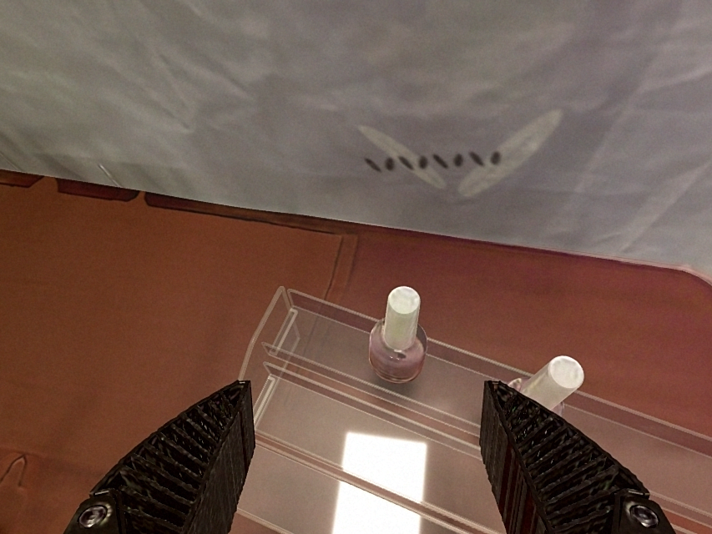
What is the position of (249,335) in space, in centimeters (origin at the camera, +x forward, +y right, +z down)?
(36.7, -8.2, 5.3)

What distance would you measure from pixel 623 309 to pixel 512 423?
29.3 centimetres

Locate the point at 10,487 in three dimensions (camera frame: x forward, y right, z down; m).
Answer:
(0.320, -0.229, 0.146)

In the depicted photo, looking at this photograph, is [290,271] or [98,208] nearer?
[290,271]

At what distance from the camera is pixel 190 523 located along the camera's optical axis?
0.098 metres

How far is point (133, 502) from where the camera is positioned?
10.6cm

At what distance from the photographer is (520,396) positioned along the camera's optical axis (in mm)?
134

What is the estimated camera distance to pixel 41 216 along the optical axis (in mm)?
429

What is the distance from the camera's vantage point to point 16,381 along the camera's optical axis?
355 mm

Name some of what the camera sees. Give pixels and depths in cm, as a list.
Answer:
- mauve nail polish bottle [391, 372]: 26.8 cm

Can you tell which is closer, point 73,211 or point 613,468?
point 613,468

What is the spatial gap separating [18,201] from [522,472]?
1.604 ft

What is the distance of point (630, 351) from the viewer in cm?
35.1

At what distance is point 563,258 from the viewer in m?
0.392

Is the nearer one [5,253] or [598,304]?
[598,304]

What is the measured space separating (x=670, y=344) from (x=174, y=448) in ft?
1.203

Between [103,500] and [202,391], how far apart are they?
25.2cm

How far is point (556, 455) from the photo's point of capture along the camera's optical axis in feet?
0.376
